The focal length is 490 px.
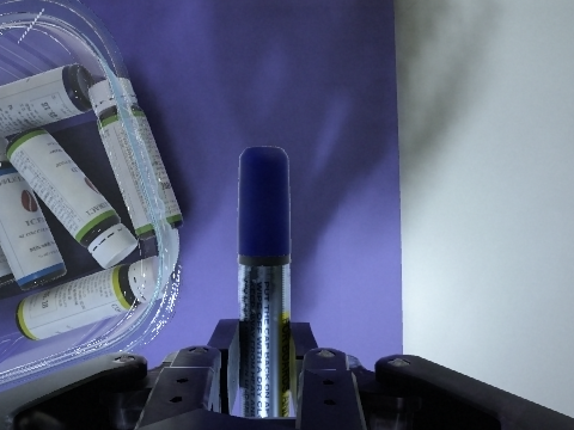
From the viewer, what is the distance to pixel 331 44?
0.242m

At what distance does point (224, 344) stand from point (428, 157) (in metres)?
0.148

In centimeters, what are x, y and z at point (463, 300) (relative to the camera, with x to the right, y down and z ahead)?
(8.7, 4.2, 24.4)

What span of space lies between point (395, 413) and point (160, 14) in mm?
219

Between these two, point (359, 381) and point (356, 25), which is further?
point (356, 25)

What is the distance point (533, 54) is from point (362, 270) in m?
0.130

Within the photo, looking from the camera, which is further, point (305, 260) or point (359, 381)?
point (305, 260)

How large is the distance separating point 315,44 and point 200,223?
107mm

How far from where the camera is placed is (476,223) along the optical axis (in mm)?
242

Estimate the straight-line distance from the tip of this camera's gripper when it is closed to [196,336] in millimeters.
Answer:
96

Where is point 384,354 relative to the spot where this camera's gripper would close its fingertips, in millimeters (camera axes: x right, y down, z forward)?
(57, 23, 74)

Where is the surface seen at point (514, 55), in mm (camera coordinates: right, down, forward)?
(107, -75, 235)

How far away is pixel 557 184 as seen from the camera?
236 millimetres

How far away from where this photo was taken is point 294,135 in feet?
0.811

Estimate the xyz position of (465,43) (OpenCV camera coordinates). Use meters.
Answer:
(0.085, -0.082, 0.237)

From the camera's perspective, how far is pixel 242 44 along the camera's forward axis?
24.7 centimetres

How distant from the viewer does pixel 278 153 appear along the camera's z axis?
6.22 inches

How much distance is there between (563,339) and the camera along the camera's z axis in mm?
240

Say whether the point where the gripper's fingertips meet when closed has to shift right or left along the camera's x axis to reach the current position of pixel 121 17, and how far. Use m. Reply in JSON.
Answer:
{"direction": "left", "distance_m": 0.078}

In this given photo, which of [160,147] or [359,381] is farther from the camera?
[160,147]

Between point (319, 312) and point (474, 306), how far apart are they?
0.248 feet

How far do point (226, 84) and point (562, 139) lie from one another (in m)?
0.164

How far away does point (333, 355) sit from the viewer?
0.130m

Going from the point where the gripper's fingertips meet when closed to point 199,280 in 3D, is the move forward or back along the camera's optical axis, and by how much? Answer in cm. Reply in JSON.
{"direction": "forward", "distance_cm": 8.3}

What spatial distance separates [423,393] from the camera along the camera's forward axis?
11.2cm
